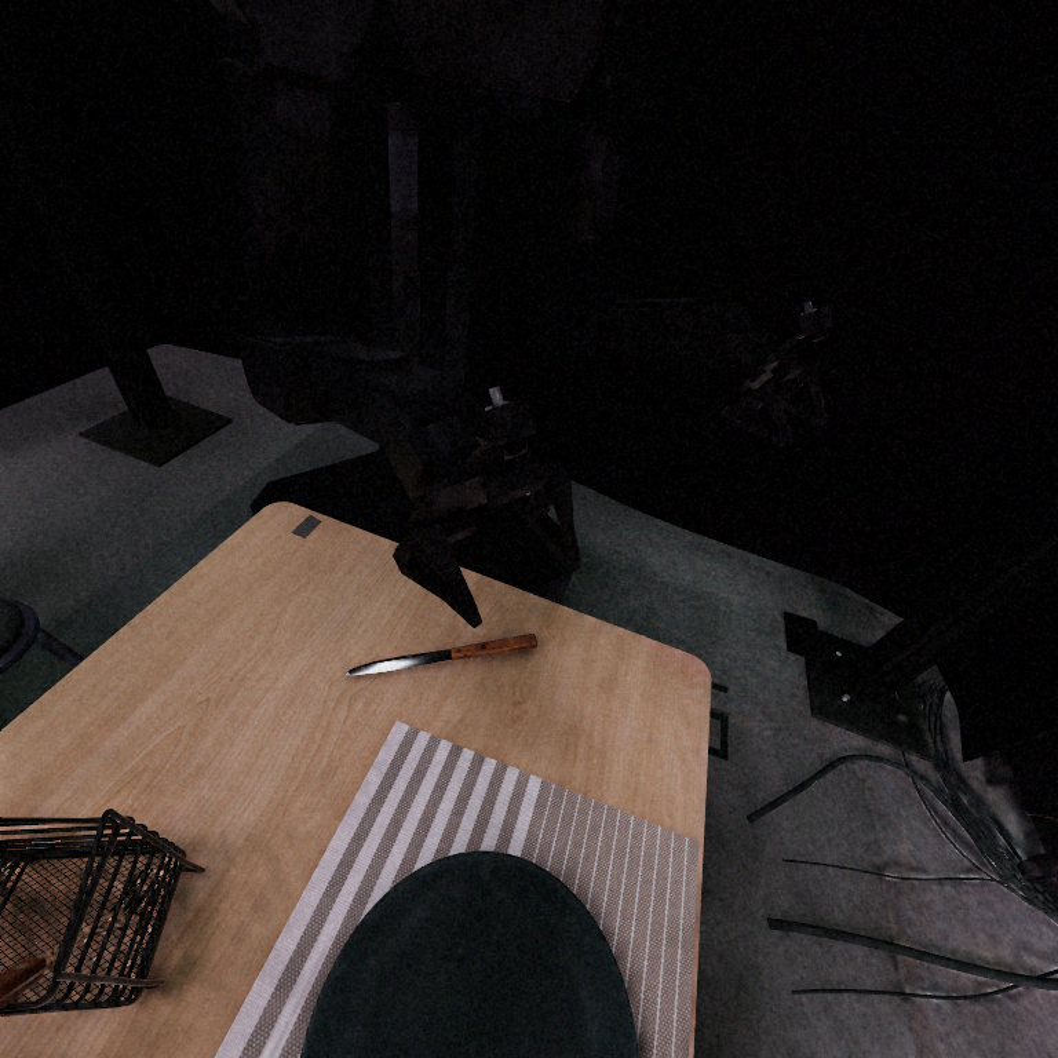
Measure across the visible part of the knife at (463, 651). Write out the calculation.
Actual span ≈ 19.9 cm
Edge pixels: (350, 670), (537, 640)
Apparent span = √((537 − 350)² + (670 − 640)²) = 189 px
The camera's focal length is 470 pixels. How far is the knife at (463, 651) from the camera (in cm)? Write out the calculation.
Depth = focal length × actual span ÷ apparent span = 470 × 19.9 ÷ 189 = 49.5 cm
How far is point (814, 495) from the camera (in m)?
1.168
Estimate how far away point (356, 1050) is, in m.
0.299
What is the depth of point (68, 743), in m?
0.397
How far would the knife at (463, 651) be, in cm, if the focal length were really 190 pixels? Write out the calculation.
Depth = focal length × actual span ÷ apparent span = 190 × 19.9 ÷ 189 = 20.0 cm
